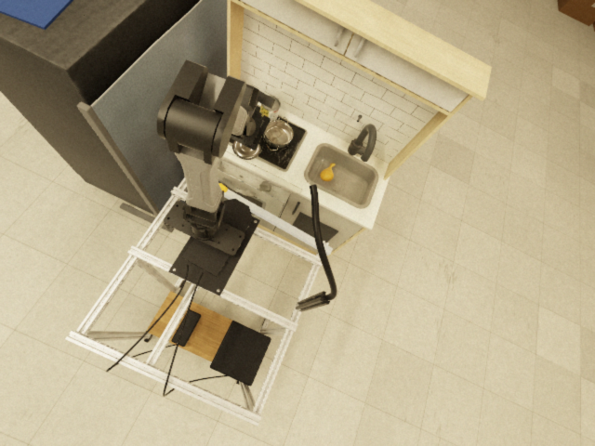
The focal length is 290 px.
Along the camera's viewing axis, the silver metal pot at pixel (273,136) is 99 cm out.
Between pixel (22,10) and pixel (330,133), the nearer to the camera turns out to be pixel (22,10).
The camera is separated from the tap spout at pixel (366,129) by 91 cm.
Pixel (323,283) appears at a camera distance of 156 cm.
A straight line from the silver metal pot at pixel (273,136) to pixel (330,133) would be 21 cm long.
The distance between the camera and pixel (128,342) comes out to 128 cm.
In this image, the depth of pixel (253,159) is roughly 95 cm.
